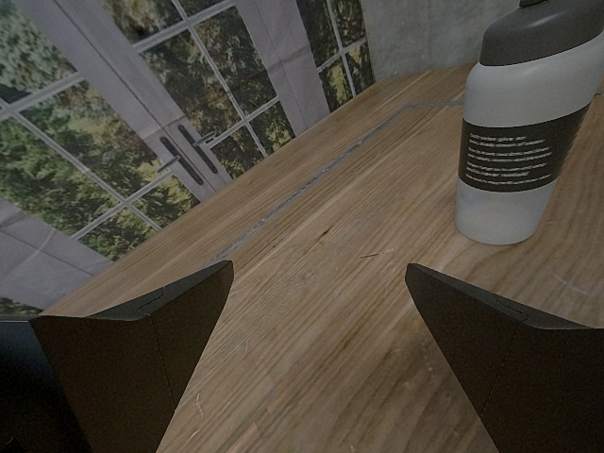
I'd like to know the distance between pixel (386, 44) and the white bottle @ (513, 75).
74.3 centimeters.
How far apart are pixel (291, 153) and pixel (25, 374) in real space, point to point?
56.5 centimeters.
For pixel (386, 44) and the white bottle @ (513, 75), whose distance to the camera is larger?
Pixel (386, 44).
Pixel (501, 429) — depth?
6.1 centimeters.
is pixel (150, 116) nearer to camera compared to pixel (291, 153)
Yes.
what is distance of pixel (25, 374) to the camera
3.7 centimeters.
